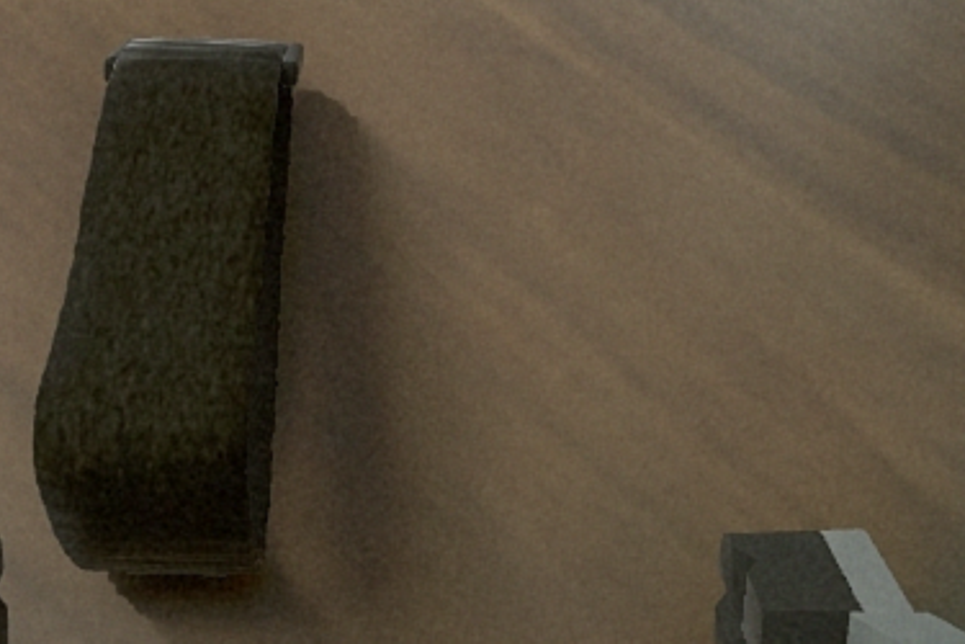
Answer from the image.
With the gripper as reference, the point at (x=119, y=627) sits to the left.
Judging by eye, the point at (x=158, y=148) is 20.2 centimeters from the camera.
The forward offset of the point at (x=119, y=627) from the gripper's fingertips along the gripper's axis is 3.4 centimeters.
According to the wrist camera, the point at (x=158, y=148) sits relative to the claw's center line at 3.4 centimeters up.
Lining my fingers up with the point at (x=158, y=148) takes a sideways move of 2.7 centimeters to the left.
